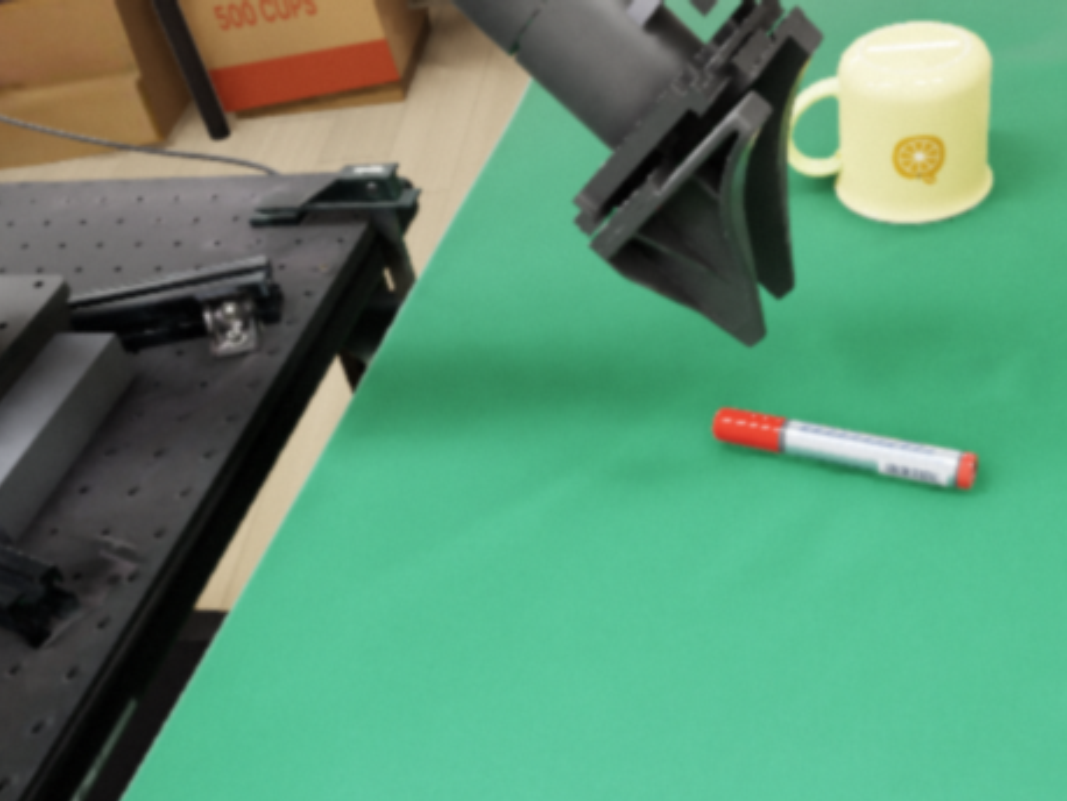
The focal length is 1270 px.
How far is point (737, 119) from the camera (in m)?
0.47
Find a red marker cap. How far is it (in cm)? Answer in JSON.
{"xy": [725, 429], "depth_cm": 62.2}
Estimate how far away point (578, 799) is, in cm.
49.4
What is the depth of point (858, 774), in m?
0.49
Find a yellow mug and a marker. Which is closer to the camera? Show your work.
Yellow mug: pixel (905, 82), depth: about 70.3 cm
Marker: pixel (886, 452), depth: about 59.2 cm
Depths: 59.2 < 70.3
Closer: marker
